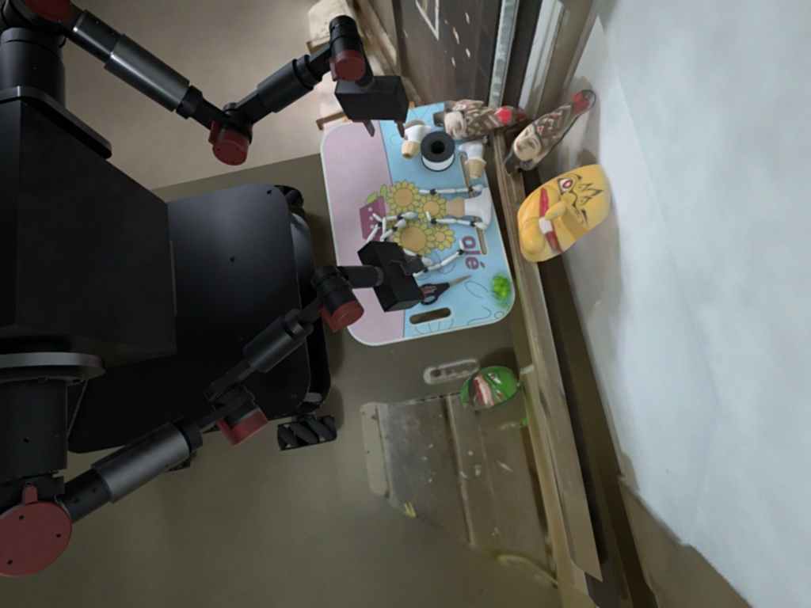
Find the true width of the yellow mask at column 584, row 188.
140 mm
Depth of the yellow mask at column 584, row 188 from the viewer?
873 mm
